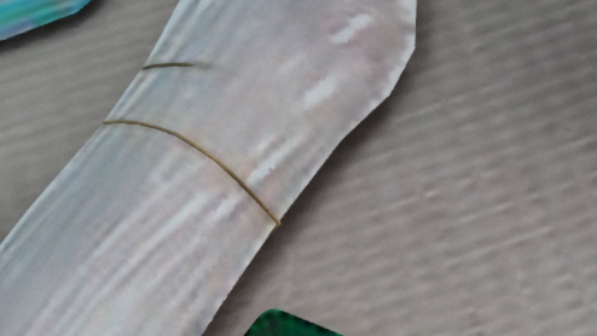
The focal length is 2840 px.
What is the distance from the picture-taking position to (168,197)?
0.99 m

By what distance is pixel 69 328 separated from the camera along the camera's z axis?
0.97 meters

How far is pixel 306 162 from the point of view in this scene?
1.02 metres

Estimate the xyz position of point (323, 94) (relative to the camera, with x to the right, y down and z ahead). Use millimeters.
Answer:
(9, -26, 1023)

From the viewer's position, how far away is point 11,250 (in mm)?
1011

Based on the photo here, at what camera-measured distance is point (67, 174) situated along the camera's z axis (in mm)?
1024

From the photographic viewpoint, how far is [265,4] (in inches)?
40.90

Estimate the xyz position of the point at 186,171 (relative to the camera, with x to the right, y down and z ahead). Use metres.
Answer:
(-0.039, 0.001, 0.999)

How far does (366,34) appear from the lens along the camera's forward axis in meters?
1.04

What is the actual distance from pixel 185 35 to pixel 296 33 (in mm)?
45

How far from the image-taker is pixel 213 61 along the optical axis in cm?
102.5

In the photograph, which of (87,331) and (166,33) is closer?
(87,331)

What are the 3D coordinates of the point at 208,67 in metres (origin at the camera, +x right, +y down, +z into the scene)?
(-0.032, -0.036, 1.024)

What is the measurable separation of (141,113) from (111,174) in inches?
1.16

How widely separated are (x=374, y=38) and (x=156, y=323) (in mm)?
143

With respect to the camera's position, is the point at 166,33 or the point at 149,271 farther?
the point at 166,33

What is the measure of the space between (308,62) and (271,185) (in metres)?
0.05

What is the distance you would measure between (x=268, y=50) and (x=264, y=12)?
19 mm

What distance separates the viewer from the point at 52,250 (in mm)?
995

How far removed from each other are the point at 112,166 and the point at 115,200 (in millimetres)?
17
